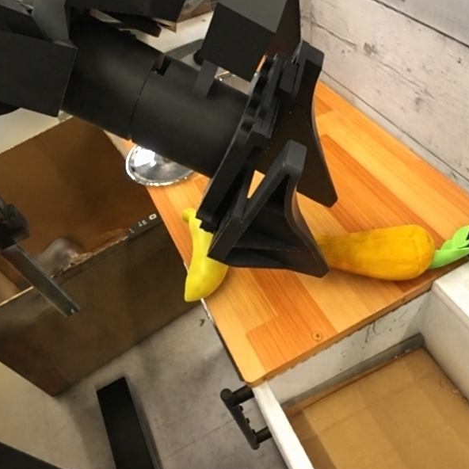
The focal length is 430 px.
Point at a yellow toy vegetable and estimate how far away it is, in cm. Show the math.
Location: (385, 255)
Endpoints: (409, 225), (415, 277)
Size in pixels = sqrt((415 - 409)**2 + (277 - 225)**2) = 52 px
Physical size ~ 3.9 cm
Distance = focal length * physical size / size in pixels = 430 * 3.9 / 52 = 32.2 cm
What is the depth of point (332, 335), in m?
0.32
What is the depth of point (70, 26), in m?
0.23
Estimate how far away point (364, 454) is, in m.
0.34
